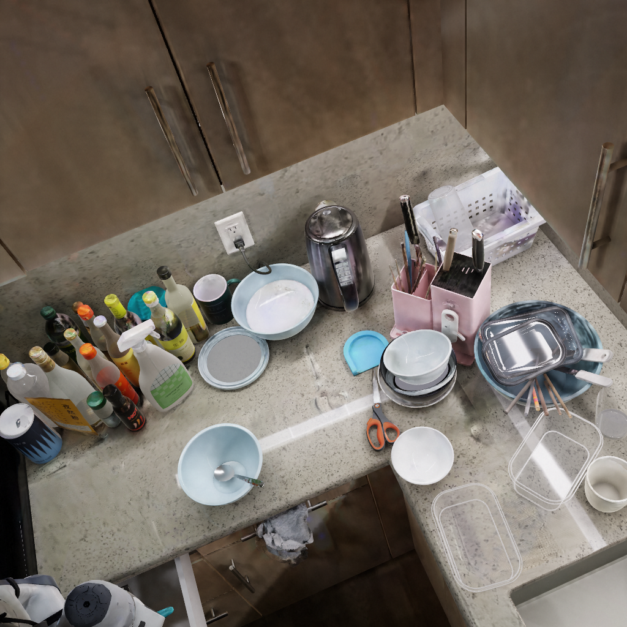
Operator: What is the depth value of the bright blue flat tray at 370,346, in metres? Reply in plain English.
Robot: The depth at the bright blue flat tray at 370,346 is 1.65 m.
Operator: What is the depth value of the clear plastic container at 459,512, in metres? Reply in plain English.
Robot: The depth at the clear plastic container at 459,512 is 1.38 m.
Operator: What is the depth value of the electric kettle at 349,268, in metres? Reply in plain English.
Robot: The depth at the electric kettle at 349,268 is 1.53 m.
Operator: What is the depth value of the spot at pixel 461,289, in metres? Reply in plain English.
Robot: The depth at the spot at pixel 461,289 is 1.42 m.
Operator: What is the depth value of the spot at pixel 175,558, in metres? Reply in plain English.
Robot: The depth at the spot at pixel 175,558 is 1.48 m.
